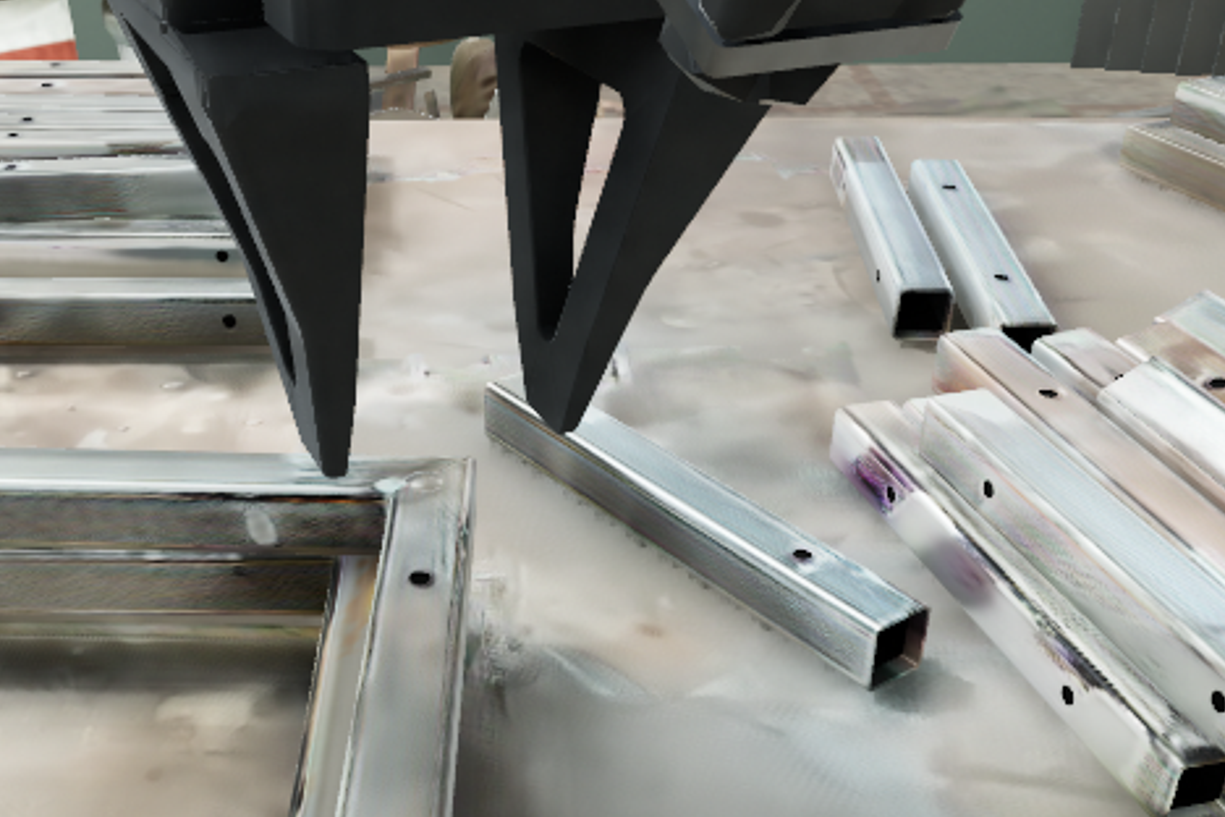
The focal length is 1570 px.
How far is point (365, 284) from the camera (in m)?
0.476
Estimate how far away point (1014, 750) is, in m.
0.286
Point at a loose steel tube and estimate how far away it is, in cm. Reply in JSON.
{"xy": [867, 650], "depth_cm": 29.5}
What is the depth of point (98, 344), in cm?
43.7
